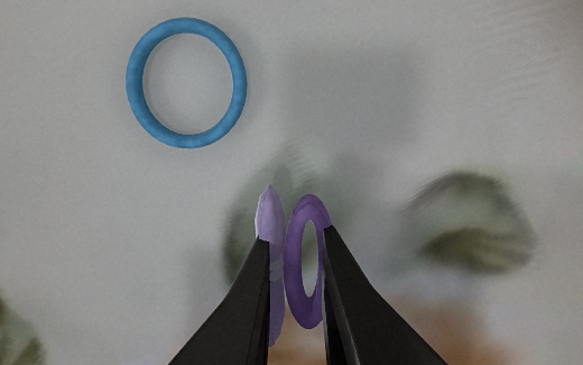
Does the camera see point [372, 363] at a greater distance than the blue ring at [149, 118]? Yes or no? no
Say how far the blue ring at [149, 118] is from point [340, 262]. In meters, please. roughly 0.079 meters
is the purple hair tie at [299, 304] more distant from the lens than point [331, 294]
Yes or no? yes
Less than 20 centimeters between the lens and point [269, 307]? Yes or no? yes
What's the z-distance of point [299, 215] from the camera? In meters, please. roughly 0.122 meters
